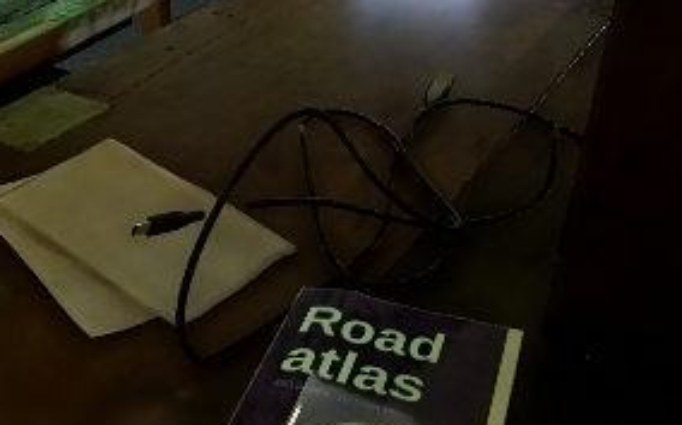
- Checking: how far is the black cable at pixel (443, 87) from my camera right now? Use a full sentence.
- Measured from the camera, the black cable at pixel (443, 87) is 62.2 centimetres away.
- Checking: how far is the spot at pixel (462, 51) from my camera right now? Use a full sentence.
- Measured from the camera, the spot at pixel (462, 51) is 71.5 centimetres away.
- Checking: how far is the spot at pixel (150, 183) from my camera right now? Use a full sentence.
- Measured from the camera, the spot at pixel (150, 183) is 52.8 centimetres away.
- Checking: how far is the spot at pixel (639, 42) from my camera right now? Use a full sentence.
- Measured from the camera, the spot at pixel (639, 42) is 32.6 centimetres away.
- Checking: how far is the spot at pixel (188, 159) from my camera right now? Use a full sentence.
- Measured from the camera, the spot at pixel (188, 159) is 56.8 centimetres away.
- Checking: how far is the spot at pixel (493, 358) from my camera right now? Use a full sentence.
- Measured from the camera, the spot at pixel (493, 358) is 37.6 centimetres away.
